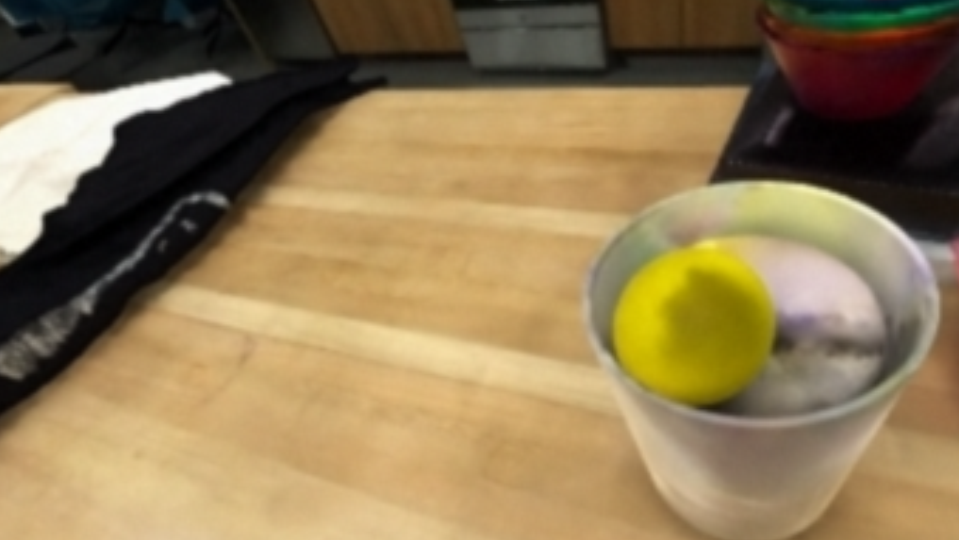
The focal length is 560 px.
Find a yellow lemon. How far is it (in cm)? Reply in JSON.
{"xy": [717, 315], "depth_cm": 13.7}
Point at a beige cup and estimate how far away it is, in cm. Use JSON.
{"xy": [717, 493], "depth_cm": 18.8}
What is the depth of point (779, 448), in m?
0.15
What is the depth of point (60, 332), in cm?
40.9
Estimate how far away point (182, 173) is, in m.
0.50
